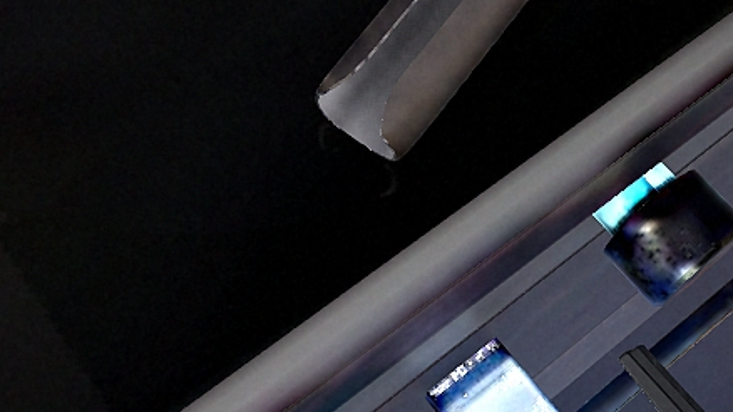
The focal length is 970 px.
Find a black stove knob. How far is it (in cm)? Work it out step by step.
Location: (665, 211)
Edges: (619, 270), (712, 185)
Size in pixels = sqrt((712 - 619)^2 + (270 - 185)^2) = 126 px
True size ≈ 3.9 cm
Distance = focal length * true size / size in pixels = 970 * 3.9 / 126 = 30.0 cm
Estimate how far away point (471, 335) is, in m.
0.361
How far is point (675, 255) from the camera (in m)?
0.291
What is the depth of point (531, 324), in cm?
44.2
